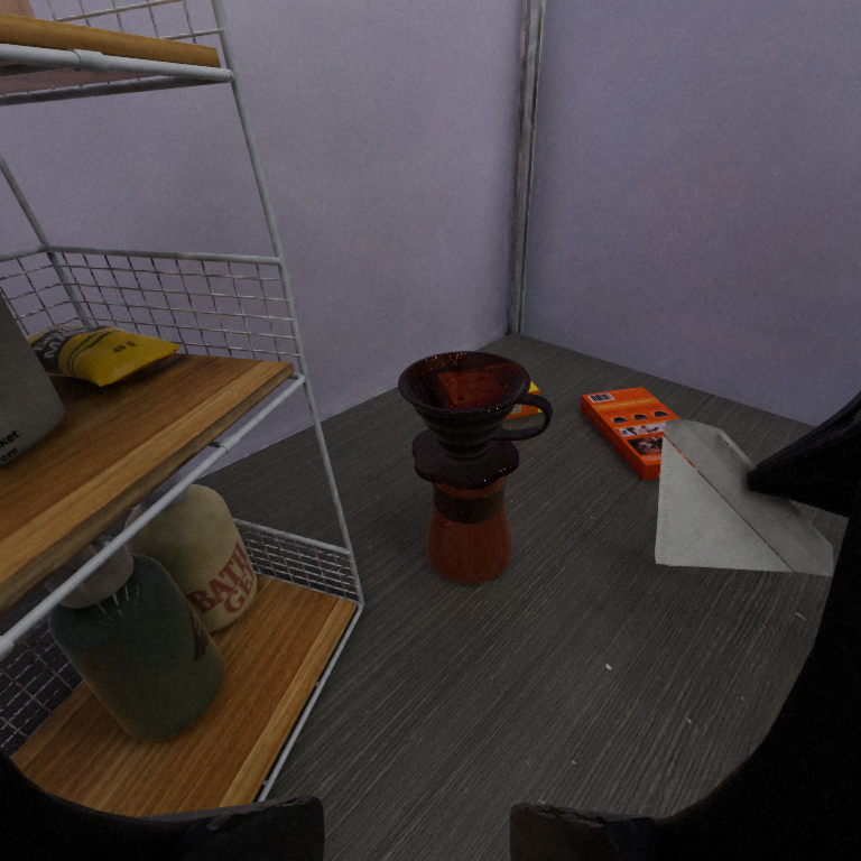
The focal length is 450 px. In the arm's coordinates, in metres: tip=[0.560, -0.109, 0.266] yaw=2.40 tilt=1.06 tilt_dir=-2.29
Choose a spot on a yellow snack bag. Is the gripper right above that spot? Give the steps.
Yellow snack bag: at (81, 355)
Where the gripper would land: below the picture
Error right in the picture ≈ -0.199 m
Error up in the picture ≈ 0.205 m
Picture right, in the arm's axes = (cos(yaw), sin(yaw)) = (cos(2.40), sin(2.40)) = (-0.737, 0.675)
Picture up, in the arm's axes = (-sin(yaw), cos(yaw)) = (-0.675, -0.737)
Move = error right × picture right + error up × picture up = -0.199 × (-0.737, 0.675) + 0.205 × (-0.675, -0.737) = (0.008, -0.285) m
Target = tip + move = (0.560, -0.109) + (0.008, -0.285) = (0.568, -0.394) m
Length of the move = √(0.008² + (-0.285)²) = 0.285 m
Lined up (within 0.02 m)? 0.285 ≥ 0.02, so no
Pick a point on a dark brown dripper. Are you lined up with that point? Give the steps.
Dark brown dripper: at (465, 388)
Where the gripper would land: below the picture
Error right in the picture ≈ 0.032 m
Error up in the picture ≈ 0.323 m
Picture right, in the arm's axes = (cos(yaw), sin(yaw)) = (cos(2.40), sin(2.40)) = (-0.737, 0.675)
Picture up, in the arm's axes = (-sin(yaw), cos(yaw)) = (-0.675, -0.737)
Move = error right × picture right + error up × picture up = 0.032 × (-0.737, 0.675) + 0.323 × (-0.675, -0.737) = (-0.242, -0.216) m
Target = tip + move = (0.560, -0.109) + (-0.242, -0.216) = (0.318, -0.325) m
Length of the move = √((-0.242)² + (-0.216)²) = 0.324 m
Lined up (within 0.02 m)? 0.324 ≥ 0.02, so no
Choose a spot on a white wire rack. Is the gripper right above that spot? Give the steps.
White wire rack: at (81, 58)
Where the gripper would land: below the picture
Error right in the picture ≈ -0.104 m
Error up in the picture ≈ 0.155 m
Picture right, in the arm's axes = (cos(yaw), sin(yaw)) = (cos(2.40), sin(2.40)) = (-0.737, 0.675)
Picture up, in the arm's axes = (-sin(yaw), cos(yaw)) = (-0.675, -0.737)
Move = error right × picture right + error up × picture up = -0.104 × (-0.737, 0.675) + 0.155 × (-0.675, -0.737) = (-0.028, -0.184) m
Target = tip + move = (0.560, -0.109) + (-0.028, -0.184) = (0.532, -0.293) m
Length of the move = √((-0.028)² + (-0.184)²) = 0.186 m
Lined up (within 0.02 m)? 0.186 ≥ 0.02, so no
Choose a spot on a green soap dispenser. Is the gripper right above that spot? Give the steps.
Green soap dispenser: at (120, 608)
Where the gripper would land: below the picture
Error right in the picture ≈ -0.190 m
Error up in the picture ≈ 0.129 m
Picture right, in the arm's axes = (cos(yaw), sin(yaw)) = (cos(2.40), sin(2.40)) = (-0.737, 0.675)
Picture up, in the arm's axes = (-sin(yaw), cos(yaw)) = (-0.675, -0.737)
Move = error right × picture right + error up × picture up = -0.190 × (-0.737, 0.675) + 0.129 × (-0.675, -0.737) = (0.053, -0.223) m
Target = tip + move = (0.560, -0.109) + (0.053, -0.223) = (0.613, -0.332) m
Length of the move = √(0.053² + (-0.223)²) = 0.229 m
Lined up (within 0.02 m)? 0.229 ≥ 0.02, so no
